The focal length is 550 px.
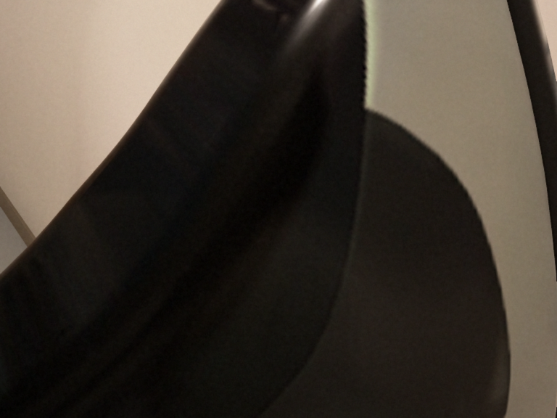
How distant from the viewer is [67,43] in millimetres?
1072

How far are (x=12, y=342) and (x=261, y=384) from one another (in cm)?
4.0

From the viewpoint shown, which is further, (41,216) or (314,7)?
(41,216)

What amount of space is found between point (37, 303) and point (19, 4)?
4.344 ft

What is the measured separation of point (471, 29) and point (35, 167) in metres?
1.48

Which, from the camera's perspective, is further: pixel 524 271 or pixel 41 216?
pixel 41 216

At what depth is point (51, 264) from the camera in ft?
0.30

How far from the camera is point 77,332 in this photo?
0.270 feet

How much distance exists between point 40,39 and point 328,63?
4.124 feet

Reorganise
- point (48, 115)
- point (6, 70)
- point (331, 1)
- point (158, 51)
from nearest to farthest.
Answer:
point (331, 1) < point (158, 51) < point (48, 115) < point (6, 70)

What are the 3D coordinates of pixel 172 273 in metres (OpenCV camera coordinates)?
(-0.015, 0.009, 0.079)

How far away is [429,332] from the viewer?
8.8 cm

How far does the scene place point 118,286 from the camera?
3.22 inches

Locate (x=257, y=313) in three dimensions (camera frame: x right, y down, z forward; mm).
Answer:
(-3, 16, 84)

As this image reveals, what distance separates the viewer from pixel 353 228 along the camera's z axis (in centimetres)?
8.2

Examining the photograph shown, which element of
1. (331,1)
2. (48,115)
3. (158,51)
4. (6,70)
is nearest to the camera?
(331,1)

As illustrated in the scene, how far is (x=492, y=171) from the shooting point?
86 millimetres

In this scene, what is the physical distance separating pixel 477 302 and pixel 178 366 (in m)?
0.05

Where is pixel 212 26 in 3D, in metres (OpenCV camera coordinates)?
(-0.011, -0.029, 0.088)

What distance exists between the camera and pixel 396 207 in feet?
0.27

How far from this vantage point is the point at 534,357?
0.325 feet

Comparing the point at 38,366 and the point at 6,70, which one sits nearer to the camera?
the point at 38,366

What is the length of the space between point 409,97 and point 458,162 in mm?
13
